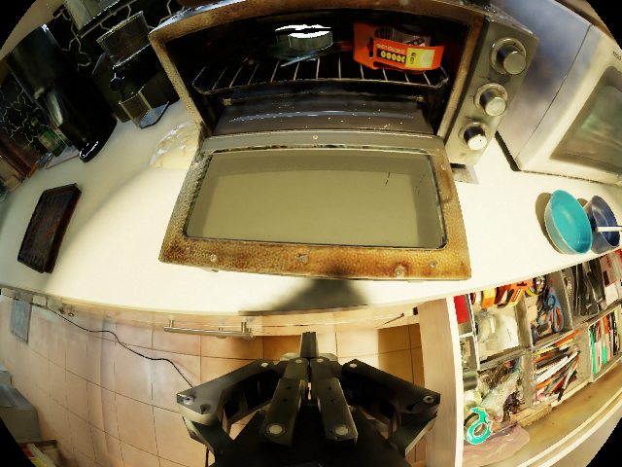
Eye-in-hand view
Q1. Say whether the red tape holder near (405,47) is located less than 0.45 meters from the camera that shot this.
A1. Yes.

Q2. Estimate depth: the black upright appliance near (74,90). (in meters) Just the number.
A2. 0.36

